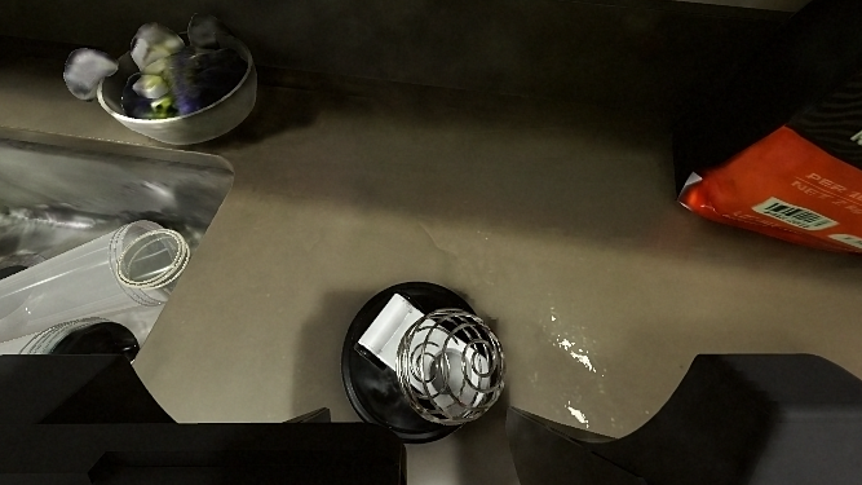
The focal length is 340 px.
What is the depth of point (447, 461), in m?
0.20
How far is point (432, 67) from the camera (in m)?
0.36
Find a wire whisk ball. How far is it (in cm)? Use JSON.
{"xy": [398, 371], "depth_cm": 16.0}
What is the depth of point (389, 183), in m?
0.31
